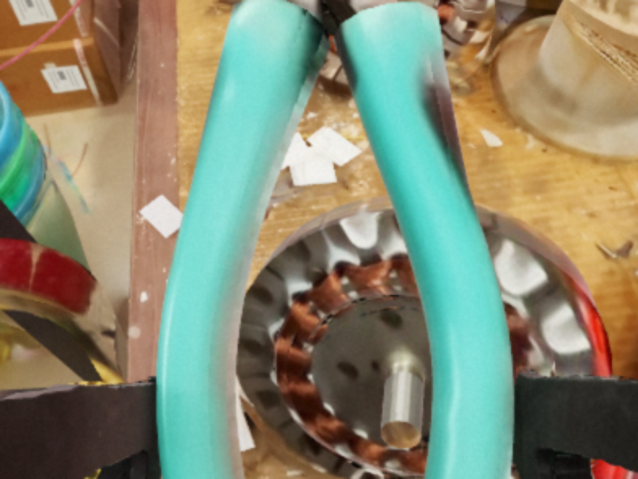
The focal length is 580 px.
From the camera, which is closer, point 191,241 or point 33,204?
point 191,241

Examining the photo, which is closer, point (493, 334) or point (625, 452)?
point (625, 452)

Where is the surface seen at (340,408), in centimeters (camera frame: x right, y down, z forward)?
(0.8, 6.6, 22.5)

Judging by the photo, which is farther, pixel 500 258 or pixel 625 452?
pixel 500 258

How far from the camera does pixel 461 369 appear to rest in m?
0.089

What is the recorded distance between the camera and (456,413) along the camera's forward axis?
0.088 m

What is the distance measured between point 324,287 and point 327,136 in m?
0.166

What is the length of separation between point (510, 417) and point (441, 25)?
30.5cm

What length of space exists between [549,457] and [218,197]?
0.062 metres

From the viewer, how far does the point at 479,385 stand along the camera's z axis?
8.8 centimetres

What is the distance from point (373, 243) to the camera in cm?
18.5

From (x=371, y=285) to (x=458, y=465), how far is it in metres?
0.102

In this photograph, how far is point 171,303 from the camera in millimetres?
88

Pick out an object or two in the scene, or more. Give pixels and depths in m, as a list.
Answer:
- teal handled pliers [422,116]: 0.092 m

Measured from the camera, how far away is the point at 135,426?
76 mm

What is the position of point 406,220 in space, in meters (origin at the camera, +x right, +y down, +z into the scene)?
(0.014, -0.003, 0.095)

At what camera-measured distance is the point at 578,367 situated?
195 mm

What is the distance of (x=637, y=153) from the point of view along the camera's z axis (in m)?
0.325
